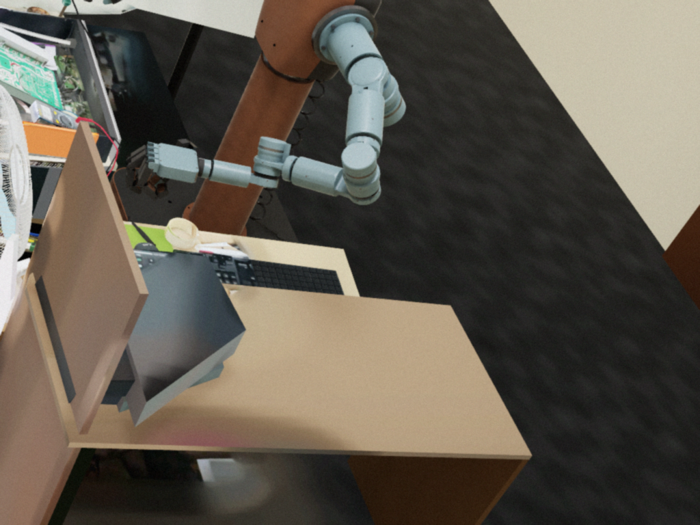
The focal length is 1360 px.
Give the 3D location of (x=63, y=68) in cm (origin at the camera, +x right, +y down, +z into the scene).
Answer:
(-74.6, -50.7, 354.8)

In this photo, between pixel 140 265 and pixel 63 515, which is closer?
pixel 140 265

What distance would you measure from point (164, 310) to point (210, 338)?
0.372 feet

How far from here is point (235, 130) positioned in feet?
11.883

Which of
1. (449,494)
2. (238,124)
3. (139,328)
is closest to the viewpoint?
(139,328)

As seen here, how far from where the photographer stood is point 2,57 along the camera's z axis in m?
3.323

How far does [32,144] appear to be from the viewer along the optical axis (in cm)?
326.1

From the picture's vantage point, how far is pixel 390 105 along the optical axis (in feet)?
10.371

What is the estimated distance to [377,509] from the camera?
365.3cm

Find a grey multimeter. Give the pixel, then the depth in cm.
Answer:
(42, 115), 323.7 cm

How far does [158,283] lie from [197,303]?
93 millimetres

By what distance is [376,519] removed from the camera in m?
3.656

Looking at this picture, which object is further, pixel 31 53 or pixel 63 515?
pixel 31 53

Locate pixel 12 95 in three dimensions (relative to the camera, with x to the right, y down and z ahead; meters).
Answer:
(-0.818, -0.405, 3.299)

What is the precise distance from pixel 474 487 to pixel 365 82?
3.316ft

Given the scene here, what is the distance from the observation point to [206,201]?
3.760 m

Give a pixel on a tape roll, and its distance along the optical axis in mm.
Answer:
[182, 243], 3202 mm

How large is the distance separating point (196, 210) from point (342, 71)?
77.9 cm

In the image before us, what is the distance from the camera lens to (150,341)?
2744 mm
